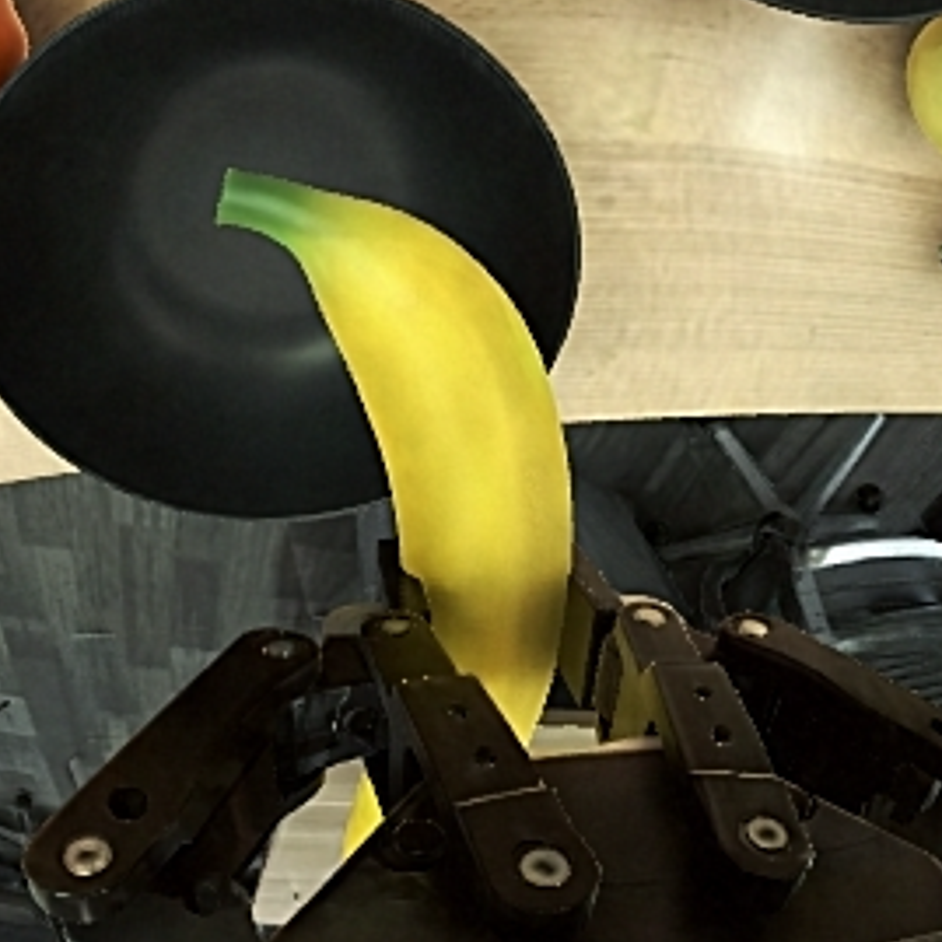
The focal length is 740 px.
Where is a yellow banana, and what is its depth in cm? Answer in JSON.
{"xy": [478, 534], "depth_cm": 12.8}
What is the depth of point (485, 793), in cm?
7.9
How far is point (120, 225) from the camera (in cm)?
21.5
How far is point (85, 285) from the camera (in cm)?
21.9
